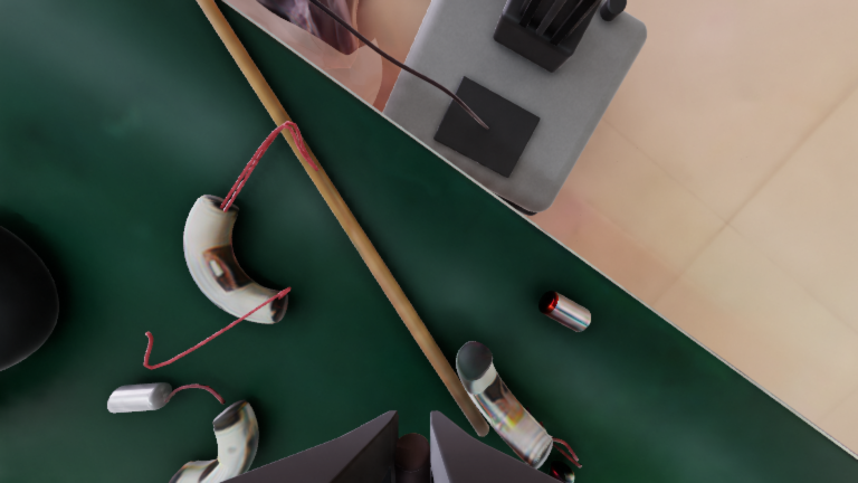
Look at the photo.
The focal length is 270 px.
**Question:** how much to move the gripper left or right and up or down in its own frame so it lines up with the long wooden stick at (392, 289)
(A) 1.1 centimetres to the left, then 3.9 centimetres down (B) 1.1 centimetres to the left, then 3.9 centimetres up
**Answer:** (B)

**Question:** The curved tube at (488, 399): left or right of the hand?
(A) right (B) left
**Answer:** (A)

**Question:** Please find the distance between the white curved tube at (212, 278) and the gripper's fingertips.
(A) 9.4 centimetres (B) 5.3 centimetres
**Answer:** (A)

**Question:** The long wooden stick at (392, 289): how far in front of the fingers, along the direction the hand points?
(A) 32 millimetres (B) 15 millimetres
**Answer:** (A)

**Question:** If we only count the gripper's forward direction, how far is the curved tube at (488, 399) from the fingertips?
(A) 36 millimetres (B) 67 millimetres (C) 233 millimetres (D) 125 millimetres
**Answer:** (A)

